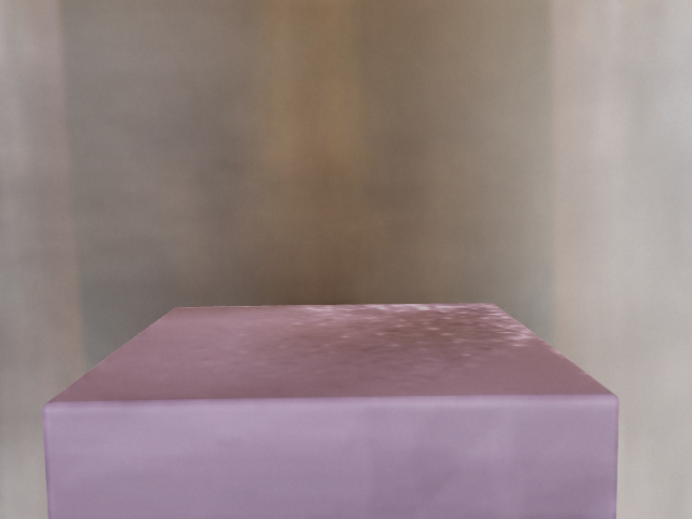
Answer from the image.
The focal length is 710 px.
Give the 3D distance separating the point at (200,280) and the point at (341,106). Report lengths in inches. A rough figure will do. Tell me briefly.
2 inches or so.
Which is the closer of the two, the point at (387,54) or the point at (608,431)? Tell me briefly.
The point at (608,431).
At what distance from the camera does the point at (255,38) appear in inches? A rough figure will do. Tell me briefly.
It's roughly 6 inches from the lens.
